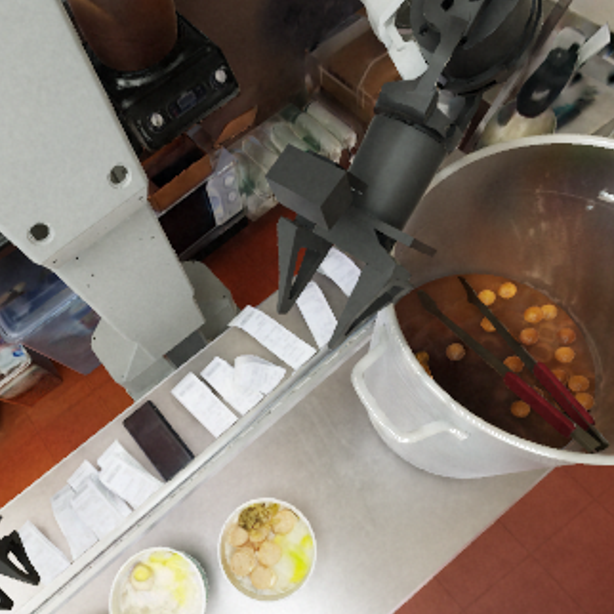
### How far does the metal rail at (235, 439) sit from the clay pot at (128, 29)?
distance from the clay pot at (128, 29) to the metal rail at (235, 439) is roughly 1081 mm

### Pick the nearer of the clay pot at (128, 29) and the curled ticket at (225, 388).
Out of the clay pot at (128, 29) and the curled ticket at (225, 388), closest to the camera is the curled ticket.

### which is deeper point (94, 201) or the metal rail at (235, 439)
Comparing point (94, 201) with the metal rail at (235, 439), the object at greater depth is the metal rail at (235, 439).

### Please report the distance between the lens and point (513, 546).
In this image, the depth of point (513, 546) is roughly 1226 mm.

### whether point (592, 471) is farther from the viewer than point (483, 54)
yes

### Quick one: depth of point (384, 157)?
The distance between the lens and point (384, 157) is 298 mm.

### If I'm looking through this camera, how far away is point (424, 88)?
From where the picture was taken, point (424, 88) is about 278 mm away.

